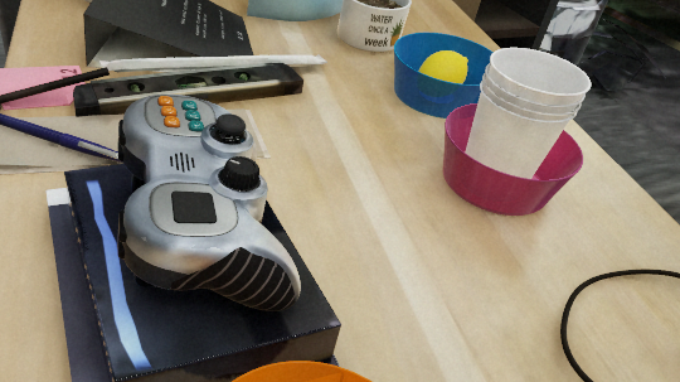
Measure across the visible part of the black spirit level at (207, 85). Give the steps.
Physical size: about 22.6 cm
Edges: (74, 101), (300, 75)
Size in the image = sqrt((300 - 74)^2 + (101 - 75)^2) = 227 px
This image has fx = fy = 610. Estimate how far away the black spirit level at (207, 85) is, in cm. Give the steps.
Distance from the camera = focal length * physical size / size in the image = 610 * 22.6 / 227 = 60.7 cm
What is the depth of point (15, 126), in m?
0.52
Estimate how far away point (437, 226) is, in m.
0.50
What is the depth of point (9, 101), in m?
0.55
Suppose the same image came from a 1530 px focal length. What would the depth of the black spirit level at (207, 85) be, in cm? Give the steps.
Distance from the camera = focal length * physical size / size in the image = 1530 * 22.6 / 227 = 152.3 cm
